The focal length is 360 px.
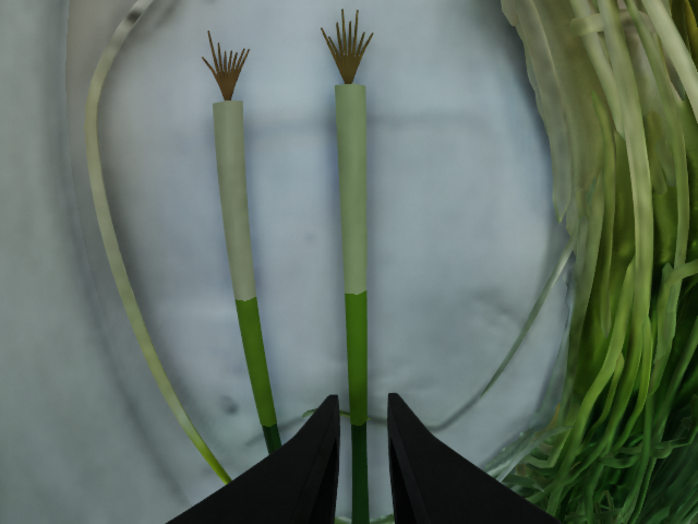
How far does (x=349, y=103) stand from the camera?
8.5 centimetres

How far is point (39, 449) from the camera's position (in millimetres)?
70

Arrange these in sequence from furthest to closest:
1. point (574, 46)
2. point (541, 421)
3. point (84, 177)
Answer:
point (541, 421) > point (84, 177) > point (574, 46)

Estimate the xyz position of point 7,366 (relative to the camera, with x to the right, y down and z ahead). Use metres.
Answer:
(-0.099, 0.030, 0.065)

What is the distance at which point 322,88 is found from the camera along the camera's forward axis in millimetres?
89

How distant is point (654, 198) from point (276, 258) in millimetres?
125

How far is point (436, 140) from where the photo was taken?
0.093 m

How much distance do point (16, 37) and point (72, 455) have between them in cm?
14.0

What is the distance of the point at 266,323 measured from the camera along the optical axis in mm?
112

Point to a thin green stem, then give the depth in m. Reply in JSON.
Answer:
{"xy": [94, 163], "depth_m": 0.090}

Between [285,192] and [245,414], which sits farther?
[245,414]

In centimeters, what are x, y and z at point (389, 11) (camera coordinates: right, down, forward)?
(1.1, -6.9, 8.1)

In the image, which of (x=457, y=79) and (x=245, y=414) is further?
(x=245, y=414)

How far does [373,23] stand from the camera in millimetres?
82

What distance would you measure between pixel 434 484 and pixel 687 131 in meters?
0.115

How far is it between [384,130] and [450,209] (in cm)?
2.9

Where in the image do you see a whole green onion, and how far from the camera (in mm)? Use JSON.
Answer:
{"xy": [356, 159], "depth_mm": 89}

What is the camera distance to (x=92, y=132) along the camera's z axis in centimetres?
8.7

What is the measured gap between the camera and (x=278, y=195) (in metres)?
0.099
